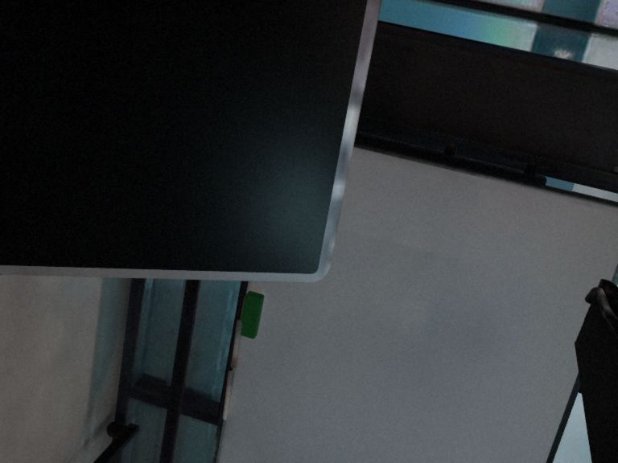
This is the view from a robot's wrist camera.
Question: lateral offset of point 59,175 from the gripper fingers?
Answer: Roughly 5.9 cm left for point 59,175.

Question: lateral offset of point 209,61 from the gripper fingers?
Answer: Roughly 1.7 cm left for point 209,61.

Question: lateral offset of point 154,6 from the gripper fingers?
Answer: Roughly 2.9 cm left for point 154,6.

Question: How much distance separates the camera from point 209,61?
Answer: Its depth is about 17.6 cm.

